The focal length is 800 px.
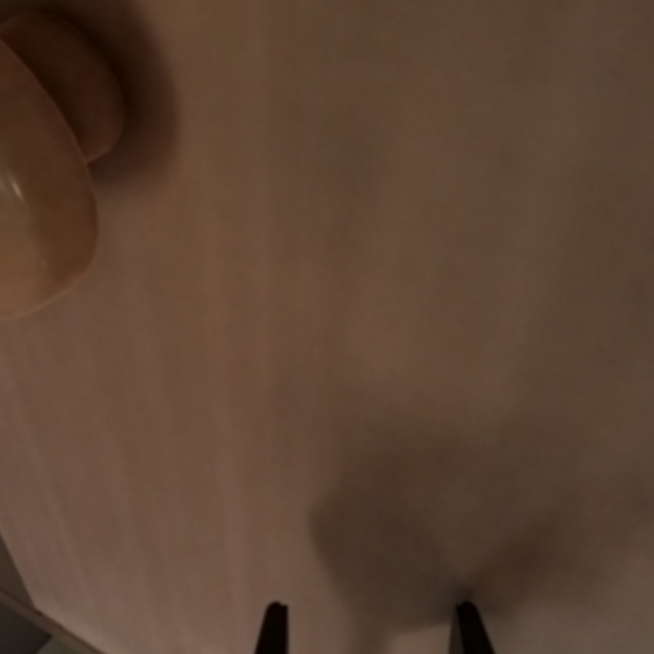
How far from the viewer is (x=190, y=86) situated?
0.08 m

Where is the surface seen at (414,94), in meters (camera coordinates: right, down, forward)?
(0.008, -0.021, 0.069)

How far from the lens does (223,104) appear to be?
80mm

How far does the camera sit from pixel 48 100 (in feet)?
0.22

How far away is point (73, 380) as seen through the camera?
13.9 centimetres

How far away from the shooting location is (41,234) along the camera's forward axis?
7.0cm

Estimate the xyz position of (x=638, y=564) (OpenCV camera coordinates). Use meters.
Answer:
(0.036, 0.027, 0.096)

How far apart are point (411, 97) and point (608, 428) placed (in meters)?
0.04

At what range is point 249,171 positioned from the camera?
85mm

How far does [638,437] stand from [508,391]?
0.01m

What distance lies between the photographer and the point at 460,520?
0.11 meters

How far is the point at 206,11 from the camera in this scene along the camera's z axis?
73mm

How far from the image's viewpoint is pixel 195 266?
0.10 meters

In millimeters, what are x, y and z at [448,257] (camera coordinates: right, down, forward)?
(12, -7, 79)
